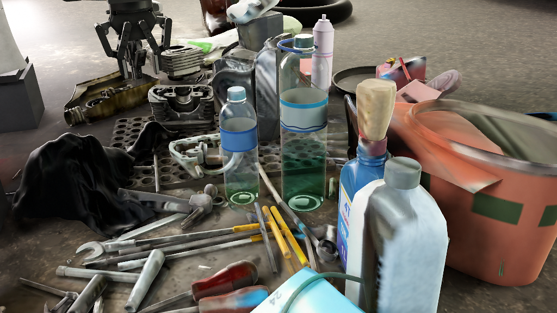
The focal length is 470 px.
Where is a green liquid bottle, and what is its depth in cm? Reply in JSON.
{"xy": [309, 69], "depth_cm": 70.0}
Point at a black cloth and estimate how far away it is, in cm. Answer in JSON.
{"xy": [78, 164], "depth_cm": 80.8}
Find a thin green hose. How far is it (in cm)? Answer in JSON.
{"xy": [283, 311], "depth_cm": 52.9}
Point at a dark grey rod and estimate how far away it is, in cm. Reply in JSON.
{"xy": [271, 258], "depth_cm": 70.4}
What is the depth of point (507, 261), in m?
0.634
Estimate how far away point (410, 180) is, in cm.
48.7
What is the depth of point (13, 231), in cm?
79.7
